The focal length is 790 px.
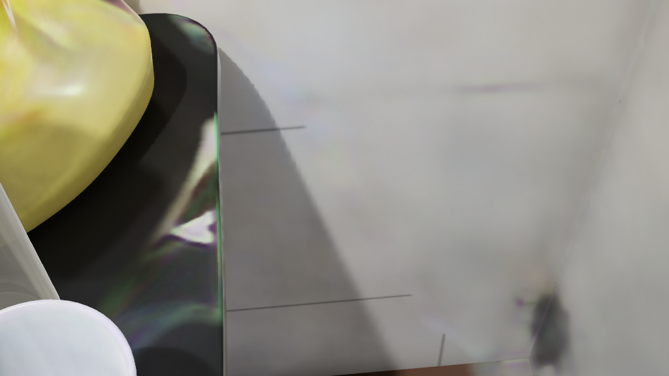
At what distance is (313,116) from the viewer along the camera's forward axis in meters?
0.681

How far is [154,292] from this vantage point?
1.411 ft

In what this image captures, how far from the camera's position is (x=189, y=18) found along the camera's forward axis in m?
0.570

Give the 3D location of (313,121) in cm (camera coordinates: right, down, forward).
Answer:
(-1.8, -5.7, 68.6)

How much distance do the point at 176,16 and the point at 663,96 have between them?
1.225 ft

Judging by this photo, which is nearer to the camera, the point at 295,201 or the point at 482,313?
the point at 295,201

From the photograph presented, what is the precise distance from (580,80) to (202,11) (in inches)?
12.60

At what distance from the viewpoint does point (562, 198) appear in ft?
2.639

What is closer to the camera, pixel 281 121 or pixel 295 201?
pixel 281 121

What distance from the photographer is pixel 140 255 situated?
0.445 meters

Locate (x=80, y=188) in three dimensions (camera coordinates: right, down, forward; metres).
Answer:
(-0.145, 0.000, 0.452)

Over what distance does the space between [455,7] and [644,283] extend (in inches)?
11.47

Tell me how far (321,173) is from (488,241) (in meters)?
0.223

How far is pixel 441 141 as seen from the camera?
0.720 meters

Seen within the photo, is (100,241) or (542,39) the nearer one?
(100,241)

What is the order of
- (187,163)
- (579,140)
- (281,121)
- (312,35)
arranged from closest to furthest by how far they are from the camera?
(187,163)
(312,35)
(281,121)
(579,140)

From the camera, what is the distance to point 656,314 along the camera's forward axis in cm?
66.3

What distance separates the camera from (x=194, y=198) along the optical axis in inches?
18.45

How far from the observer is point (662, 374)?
663 mm

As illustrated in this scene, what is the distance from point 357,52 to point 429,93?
0.263 ft

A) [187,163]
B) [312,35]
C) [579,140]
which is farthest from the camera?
[579,140]

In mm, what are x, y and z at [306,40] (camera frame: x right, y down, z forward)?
(-21, -114, 614)

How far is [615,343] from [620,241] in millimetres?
106
